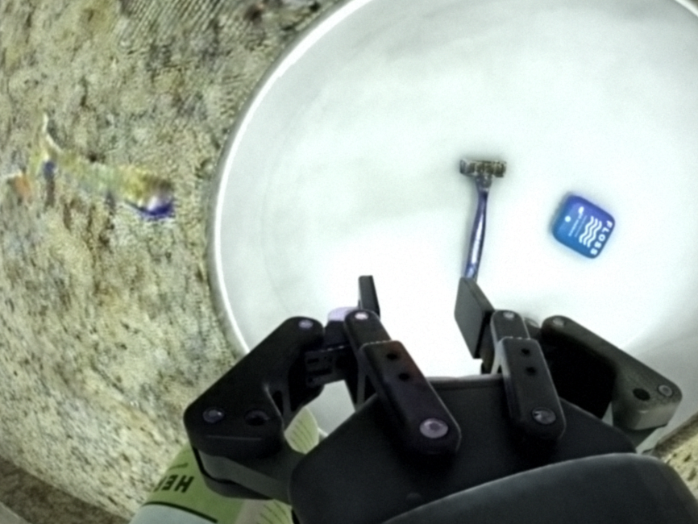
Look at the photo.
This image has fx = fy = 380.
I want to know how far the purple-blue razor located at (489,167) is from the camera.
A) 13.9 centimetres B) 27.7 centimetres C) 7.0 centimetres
B
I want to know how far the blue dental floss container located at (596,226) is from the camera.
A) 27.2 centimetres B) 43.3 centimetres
A
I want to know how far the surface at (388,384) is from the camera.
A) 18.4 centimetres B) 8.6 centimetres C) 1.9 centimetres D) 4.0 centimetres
B
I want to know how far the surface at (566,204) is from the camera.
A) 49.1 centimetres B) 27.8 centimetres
B
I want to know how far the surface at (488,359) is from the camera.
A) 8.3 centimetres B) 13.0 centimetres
B
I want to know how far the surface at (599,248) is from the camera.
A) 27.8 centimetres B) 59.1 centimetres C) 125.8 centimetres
A
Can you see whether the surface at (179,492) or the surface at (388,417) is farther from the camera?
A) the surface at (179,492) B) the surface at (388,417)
A
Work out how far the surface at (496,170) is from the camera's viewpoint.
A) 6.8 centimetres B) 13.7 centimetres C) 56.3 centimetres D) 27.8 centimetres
D
